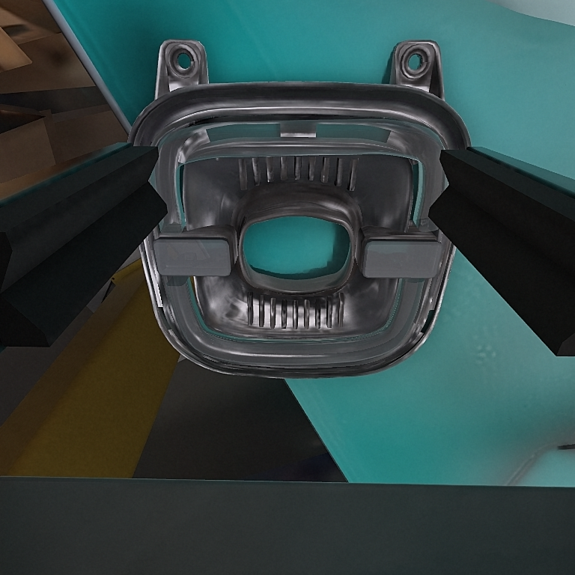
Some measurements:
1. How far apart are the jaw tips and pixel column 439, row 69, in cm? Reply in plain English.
The gap between the jaw tips and pixel column 439, row 69 is about 5.7 cm.
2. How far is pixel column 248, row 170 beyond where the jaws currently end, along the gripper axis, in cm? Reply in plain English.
The approach depth from the fingertips to pixel column 248, row 170 is about 1.4 cm.
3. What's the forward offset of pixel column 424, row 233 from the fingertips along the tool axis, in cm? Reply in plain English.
In the gripper's forward direction, the gap from the tips to pixel column 424, row 233 measures 0.9 cm.
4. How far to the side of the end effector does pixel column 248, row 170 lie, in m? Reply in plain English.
The sideways correction needed to align the end effector with pixel column 248, row 170 is 0.018 m to the left.
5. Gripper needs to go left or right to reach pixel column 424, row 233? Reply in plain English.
From the hand's current position, pixel column 424, row 233 is to the right.
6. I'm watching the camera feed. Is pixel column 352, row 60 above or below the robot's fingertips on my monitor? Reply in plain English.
In the camera image, pixel column 352, row 60 is above the robot's fingertips.
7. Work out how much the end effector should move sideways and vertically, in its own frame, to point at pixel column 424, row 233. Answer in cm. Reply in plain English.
To center pixel column 424, row 233 on the tool axis, the gripper moves 4.9 cm to the right and 2.5 cm down.
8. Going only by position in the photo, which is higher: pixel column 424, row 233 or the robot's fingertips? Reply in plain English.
The robot's fingertips are higher in the photo.
